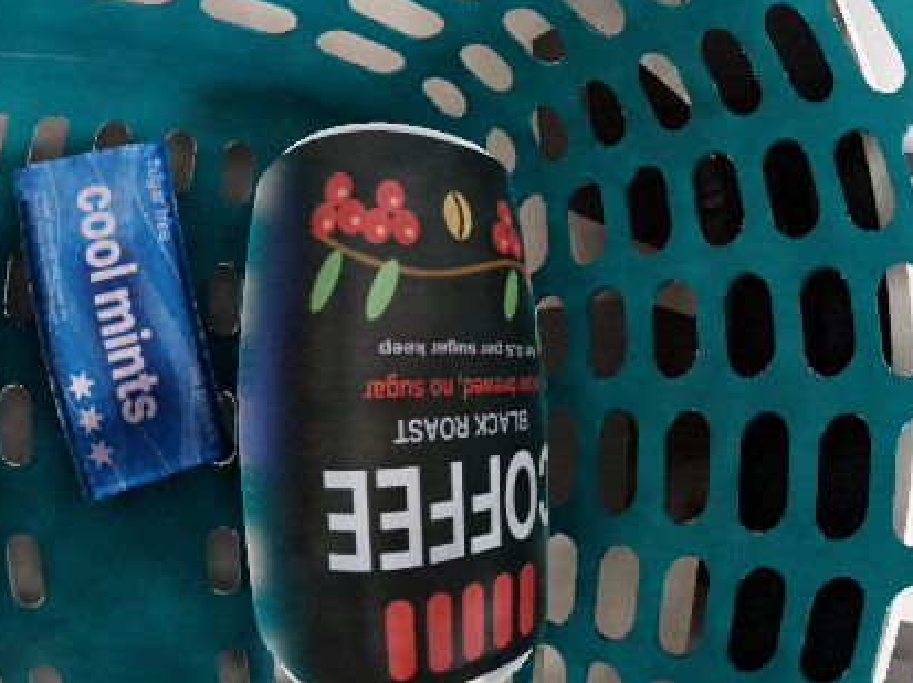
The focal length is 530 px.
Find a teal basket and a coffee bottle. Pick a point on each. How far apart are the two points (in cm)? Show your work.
Teal basket: at (191, 69), depth ≈ 12.4 cm
Coffee bottle: at (432, 341), depth ≈ 9.5 cm
Difference across the image ≈ 10.7 cm
Depth difference = 12.4 - 9.5 = 2.9 cm
Distance = √(difference across the image² + depth difference²) = √(10.7² + 2.9²) = 11.1 cm
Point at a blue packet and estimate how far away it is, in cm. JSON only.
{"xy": [116, 206], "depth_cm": 10.3}
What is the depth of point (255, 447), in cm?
10.6
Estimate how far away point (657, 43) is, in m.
0.102
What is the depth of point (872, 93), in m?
0.074
